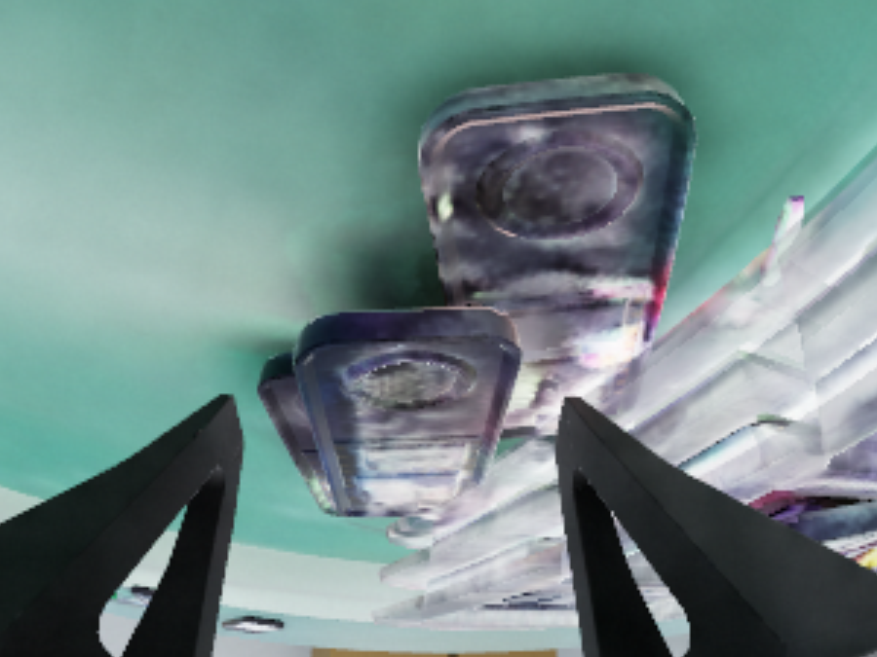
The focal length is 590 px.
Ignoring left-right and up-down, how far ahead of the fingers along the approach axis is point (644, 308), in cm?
About 1.8 centimetres.

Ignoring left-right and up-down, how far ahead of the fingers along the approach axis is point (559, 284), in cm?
About 1.5 centimetres.

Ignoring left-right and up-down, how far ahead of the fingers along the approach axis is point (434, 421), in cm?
About 1.9 centimetres.

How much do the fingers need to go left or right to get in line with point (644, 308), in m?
0.054 metres right.

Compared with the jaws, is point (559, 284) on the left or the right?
Right.

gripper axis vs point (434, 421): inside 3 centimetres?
Yep.

